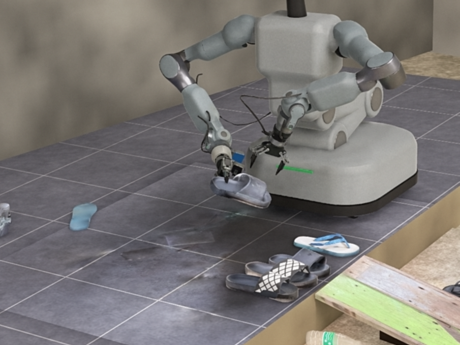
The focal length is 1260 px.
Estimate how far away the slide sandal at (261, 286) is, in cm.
441.0
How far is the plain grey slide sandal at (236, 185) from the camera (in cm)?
471.5
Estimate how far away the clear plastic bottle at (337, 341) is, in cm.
426.1
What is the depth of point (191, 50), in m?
4.93
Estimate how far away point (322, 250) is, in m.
4.62
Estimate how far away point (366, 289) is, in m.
4.38
